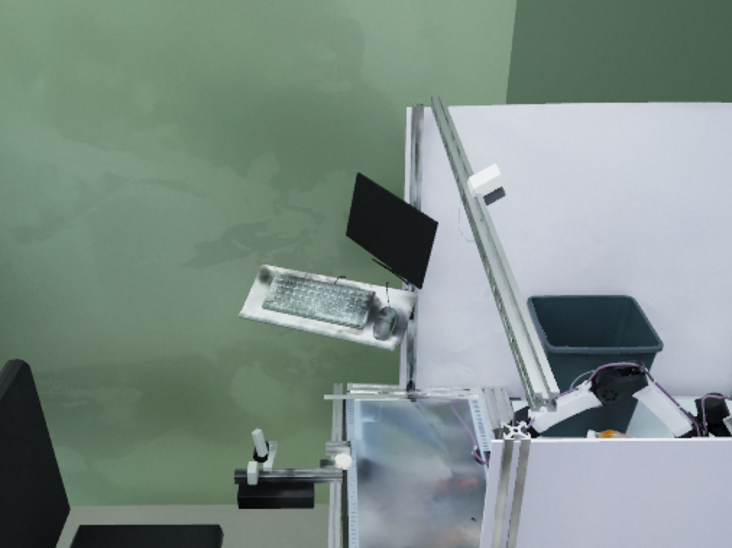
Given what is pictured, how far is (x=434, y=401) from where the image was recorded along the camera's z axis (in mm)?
2329

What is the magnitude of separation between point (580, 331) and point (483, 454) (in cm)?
49.2

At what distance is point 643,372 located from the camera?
190.8cm

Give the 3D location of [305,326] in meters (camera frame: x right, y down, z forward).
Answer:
(-0.175, 0.152, 2.125)

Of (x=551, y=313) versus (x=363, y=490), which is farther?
(x=551, y=313)

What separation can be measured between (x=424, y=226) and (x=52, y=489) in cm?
127.9

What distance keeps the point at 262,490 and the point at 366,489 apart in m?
0.286

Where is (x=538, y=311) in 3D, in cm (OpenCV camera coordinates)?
(52.1, 11.4, 223.6)

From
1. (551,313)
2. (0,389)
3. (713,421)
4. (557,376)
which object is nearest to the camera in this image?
(0,389)

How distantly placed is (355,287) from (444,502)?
0.655 metres

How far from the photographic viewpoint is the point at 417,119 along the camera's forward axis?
1.920 meters

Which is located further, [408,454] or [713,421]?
[408,454]

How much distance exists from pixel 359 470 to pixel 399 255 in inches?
24.43

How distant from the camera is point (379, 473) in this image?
2.059 metres

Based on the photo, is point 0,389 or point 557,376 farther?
point 557,376

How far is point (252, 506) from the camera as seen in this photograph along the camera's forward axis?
1981mm

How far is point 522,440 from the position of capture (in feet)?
2.735

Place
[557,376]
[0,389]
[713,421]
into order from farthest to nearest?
[557,376]
[713,421]
[0,389]

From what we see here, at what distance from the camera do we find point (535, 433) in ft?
6.600

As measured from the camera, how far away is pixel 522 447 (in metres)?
0.839

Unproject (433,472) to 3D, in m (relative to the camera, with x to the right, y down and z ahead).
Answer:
(0.189, 0.558, 2.065)

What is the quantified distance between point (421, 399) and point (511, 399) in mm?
289

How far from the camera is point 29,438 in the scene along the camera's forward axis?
1880 millimetres
